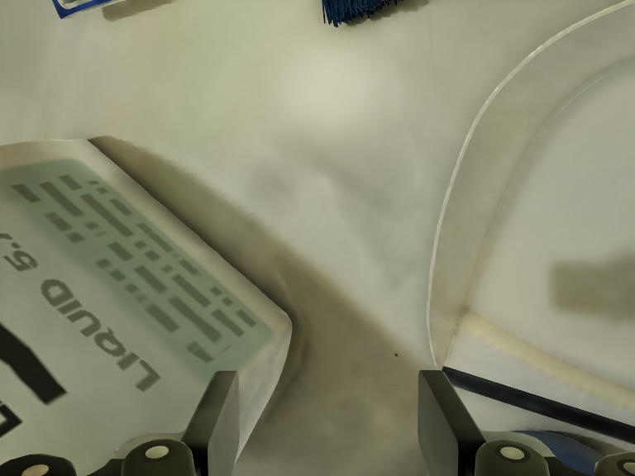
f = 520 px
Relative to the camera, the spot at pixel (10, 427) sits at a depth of 172 mm.
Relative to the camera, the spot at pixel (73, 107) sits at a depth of 338 mm.
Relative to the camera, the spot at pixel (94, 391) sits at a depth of 198 mm.
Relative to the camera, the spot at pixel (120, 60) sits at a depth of 313 mm.
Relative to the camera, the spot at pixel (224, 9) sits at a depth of 276 mm.
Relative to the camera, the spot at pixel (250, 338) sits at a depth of 268 mm.
